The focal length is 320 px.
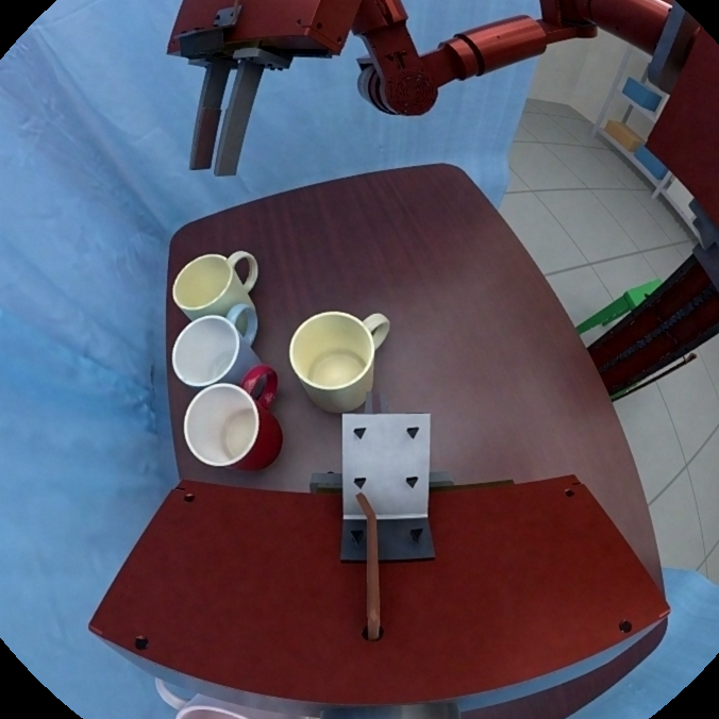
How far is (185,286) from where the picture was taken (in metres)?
0.363

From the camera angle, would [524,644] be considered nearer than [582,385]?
Yes

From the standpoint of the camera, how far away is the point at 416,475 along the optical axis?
9.5 cm

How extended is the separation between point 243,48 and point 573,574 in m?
0.318

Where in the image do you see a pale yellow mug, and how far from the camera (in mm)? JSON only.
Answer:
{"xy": [338, 363], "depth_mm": 394}

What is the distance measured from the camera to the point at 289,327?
42.4 centimetres

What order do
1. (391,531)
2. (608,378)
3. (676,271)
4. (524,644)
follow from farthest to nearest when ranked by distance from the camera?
(608,378) > (676,271) > (391,531) > (524,644)

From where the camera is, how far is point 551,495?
9.8 cm

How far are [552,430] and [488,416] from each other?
95 millimetres

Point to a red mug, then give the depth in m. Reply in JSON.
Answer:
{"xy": [252, 442], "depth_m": 0.272}

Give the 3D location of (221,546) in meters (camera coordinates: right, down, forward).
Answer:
(-0.043, 0.058, 0.082)

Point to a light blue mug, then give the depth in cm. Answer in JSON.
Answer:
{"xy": [195, 358], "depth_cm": 34.9}

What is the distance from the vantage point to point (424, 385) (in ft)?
1.274

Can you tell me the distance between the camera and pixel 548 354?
0.399 m

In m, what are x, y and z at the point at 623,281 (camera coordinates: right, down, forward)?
(1.482, -0.426, 1.333)

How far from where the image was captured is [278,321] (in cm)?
42.7

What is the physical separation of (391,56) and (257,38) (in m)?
0.166

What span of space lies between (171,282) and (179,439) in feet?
0.865

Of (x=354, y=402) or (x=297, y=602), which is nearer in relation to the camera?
(x=297, y=602)

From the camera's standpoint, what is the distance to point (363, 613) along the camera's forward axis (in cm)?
6.4
